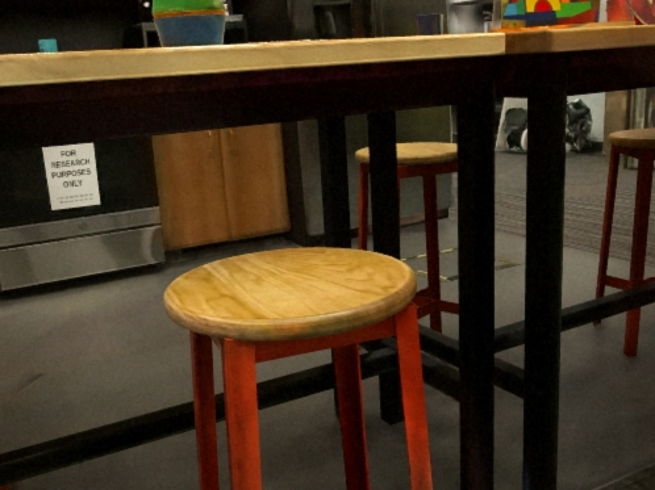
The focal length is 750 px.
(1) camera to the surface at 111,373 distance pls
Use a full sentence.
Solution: The surface at 111,373 has a depth from the camera of 241cm.
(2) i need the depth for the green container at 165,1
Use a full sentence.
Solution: The distance from the camera to the green container at 165,1 is 118cm.
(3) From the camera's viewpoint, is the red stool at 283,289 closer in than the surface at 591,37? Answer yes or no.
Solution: Yes
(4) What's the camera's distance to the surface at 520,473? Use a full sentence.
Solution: The camera is separated from the surface at 520,473 by 170cm.
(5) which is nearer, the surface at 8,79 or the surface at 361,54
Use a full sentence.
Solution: Of the surface at 361,54 and the surface at 8,79, the one nearer the lens is the surface at 8,79.
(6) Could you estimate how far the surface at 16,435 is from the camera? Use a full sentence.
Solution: The z-distance from the camera to the surface at 16,435 is 203cm.
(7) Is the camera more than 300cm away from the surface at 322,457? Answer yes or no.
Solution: No
